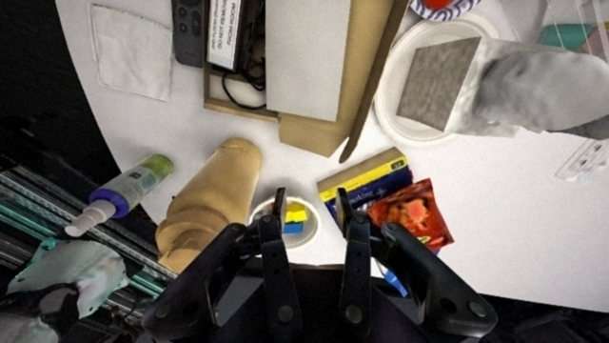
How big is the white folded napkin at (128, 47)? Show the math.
Physical size ≈ 12.0 cm
Opposite edges: (118, 89), (137, 16)
Apparent size = √((137 - 118)² + (89 - 16)²) = 75 px
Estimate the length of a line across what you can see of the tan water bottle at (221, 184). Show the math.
Physical size ≈ 8.3 cm
Opposite edges: (193, 176), (253, 194)
Apparent size = √((253 - 193)² + (194 - 176)²) = 63 px
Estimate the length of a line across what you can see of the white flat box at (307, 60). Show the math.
Physical size ≈ 11.8 cm
Opposite edges: (265, 60), (344, 60)
Apparent size = 344 - 265 = 79 px
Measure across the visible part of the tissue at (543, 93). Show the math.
Physical size ≈ 8.5 cm
Opposite edges: (539, 134), (548, 51)
Apparent size = √((548 - 539)² + (134 - 51)²) = 83 px
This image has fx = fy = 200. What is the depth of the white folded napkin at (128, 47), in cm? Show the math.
Distance from the camera = focal length × physical size / apparent size = 200 × 12.0 / 75 = 32.0 cm
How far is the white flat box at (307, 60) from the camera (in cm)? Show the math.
Distance from the camera = focal length × physical size / apparent size = 200 × 11.8 / 79 = 29.9 cm
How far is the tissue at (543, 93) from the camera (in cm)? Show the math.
Distance from the camera = focal length × physical size / apparent size = 200 × 8.5 / 83 = 20.5 cm
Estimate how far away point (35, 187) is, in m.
0.39
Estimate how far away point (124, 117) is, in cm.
36.6
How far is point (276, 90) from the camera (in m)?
0.32
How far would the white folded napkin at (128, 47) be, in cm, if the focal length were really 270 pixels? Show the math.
Distance from the camera = focal length × physical size / apparent size = 270 × 12.0 / 75 = 43.2 cm
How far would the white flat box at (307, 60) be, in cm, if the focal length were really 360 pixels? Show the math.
Distance from the camera = focal length × physical size / apparent size = 360 × 11.8 / 79 = 53.8 cm
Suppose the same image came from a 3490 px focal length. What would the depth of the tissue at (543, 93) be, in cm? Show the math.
Distance from the camera = focal length × physical size / apparent size = 3490 × 8.5 / 83 = 357.4 cm
